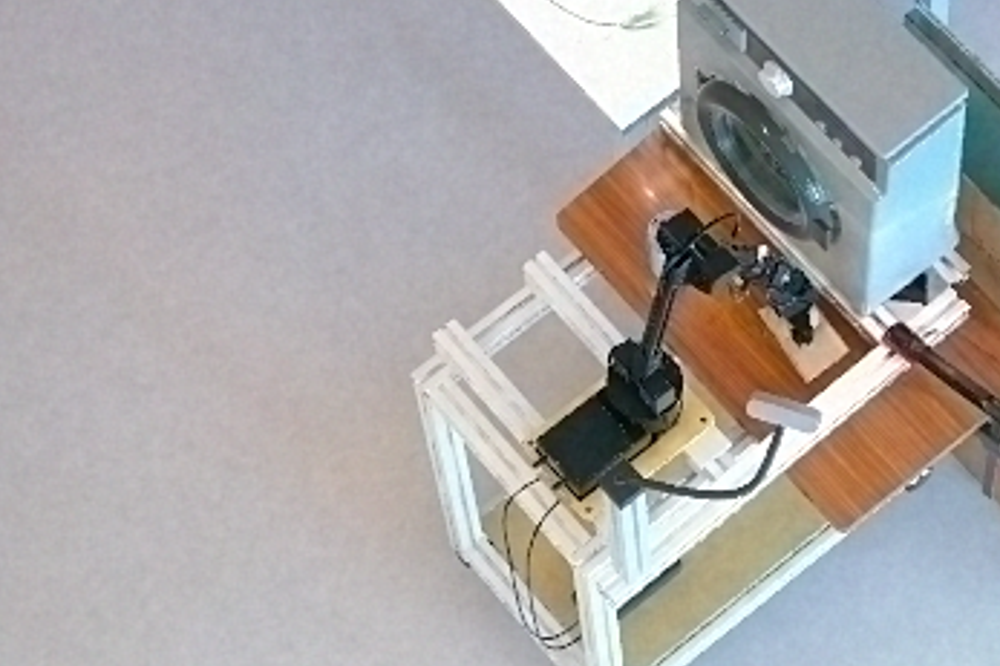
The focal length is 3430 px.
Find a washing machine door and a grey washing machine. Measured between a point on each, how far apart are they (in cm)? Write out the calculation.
Washing machine door: at (796, 197), depth ≈ 444.4 cm
Grey washing machine: at (874, 93), depth ≈ 420.1 cm
Offset in the image plane ≈ 15.4 cm
Depth offset = 444.4 - 420.1 = 24.3 cm
Total distance = √(offset in the image plane² + depth offset²) = √(15.4² + 24.3²) = 28.8 cm
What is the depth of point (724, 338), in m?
4.590
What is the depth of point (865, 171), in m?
4.239
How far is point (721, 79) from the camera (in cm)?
451.6
